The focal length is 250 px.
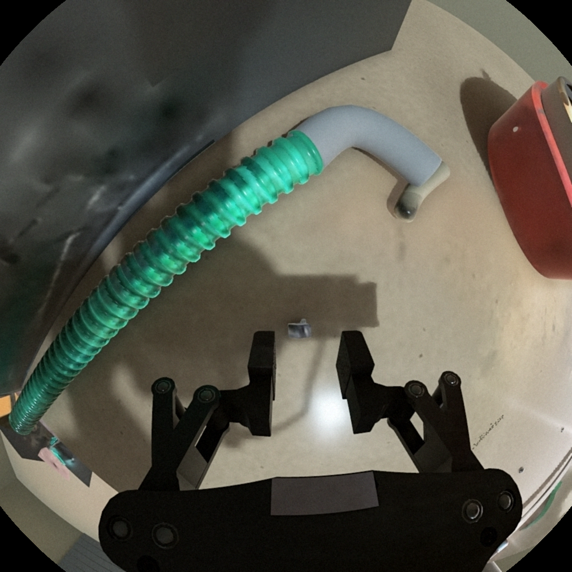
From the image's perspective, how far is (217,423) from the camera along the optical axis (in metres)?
0.06

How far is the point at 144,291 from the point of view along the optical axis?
9.5cm

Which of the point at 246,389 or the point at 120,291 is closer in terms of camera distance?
the point at 246,389

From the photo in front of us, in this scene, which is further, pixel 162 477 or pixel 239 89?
pixel 239 89

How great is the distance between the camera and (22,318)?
83mm

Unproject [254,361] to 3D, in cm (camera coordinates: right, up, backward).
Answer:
(-0.9, -2.3, -7.2)

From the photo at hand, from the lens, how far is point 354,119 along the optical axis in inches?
3.69

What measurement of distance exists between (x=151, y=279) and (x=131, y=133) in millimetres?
62

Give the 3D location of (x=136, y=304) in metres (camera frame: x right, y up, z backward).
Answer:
(-0.067, -0.008, -0.097)

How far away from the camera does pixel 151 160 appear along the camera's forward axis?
93 millimetres

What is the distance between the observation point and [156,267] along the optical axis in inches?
3.70

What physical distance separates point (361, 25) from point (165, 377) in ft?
0.65

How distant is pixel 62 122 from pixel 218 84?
0.217 ft

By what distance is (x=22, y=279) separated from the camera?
0.231 feet

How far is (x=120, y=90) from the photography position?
52 millimetres

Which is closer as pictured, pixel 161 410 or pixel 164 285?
pixel 161 410

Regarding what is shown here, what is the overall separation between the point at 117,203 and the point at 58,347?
0.08m
